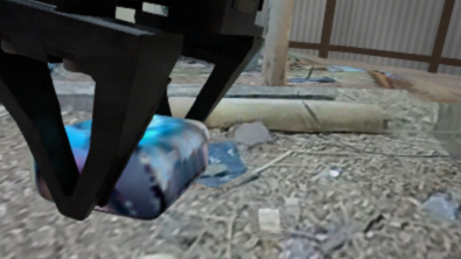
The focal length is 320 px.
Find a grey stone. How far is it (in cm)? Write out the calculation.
Location: (259, 142)
Opposite edges: (234, 142), (269, 132)
Size in the image = √((269 − 234)² + (142 − 132)²) = 36 px
Real size ≈ 8.7 cm
Distance from the camera = focal length × real size ÷ size in the image = 320 × 8.7 ÷ 36 = 77.3 cm
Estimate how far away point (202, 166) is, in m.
0.158
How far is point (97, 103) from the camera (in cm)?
8.7
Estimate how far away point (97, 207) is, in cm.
12.2
